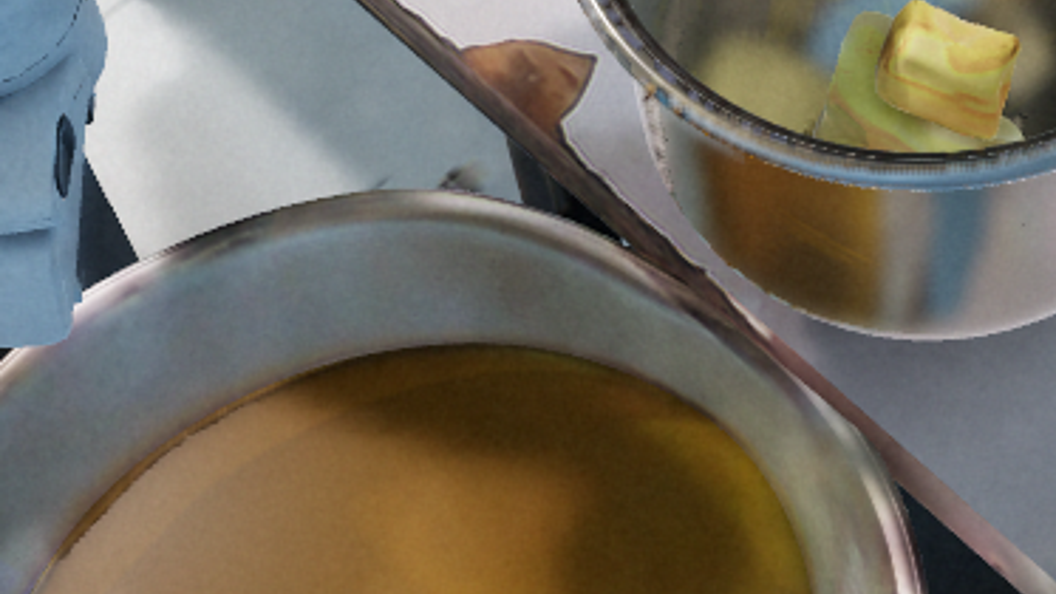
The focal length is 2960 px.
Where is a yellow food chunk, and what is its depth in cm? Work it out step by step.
Position in the image: (930, 72)
Opposite edges: (883, 45), (1007, 93)
Span in pixels = √((1007 − 883)² + (93 − 45)²) = 133 px
Physical span ≈ 7.0 cm
Depth = focal length × physical span / span in pixels = 2960 × 7.0 / 133 = 155.8 cm
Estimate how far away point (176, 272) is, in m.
1.682
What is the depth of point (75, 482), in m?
1.694
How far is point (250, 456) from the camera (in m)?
1.716
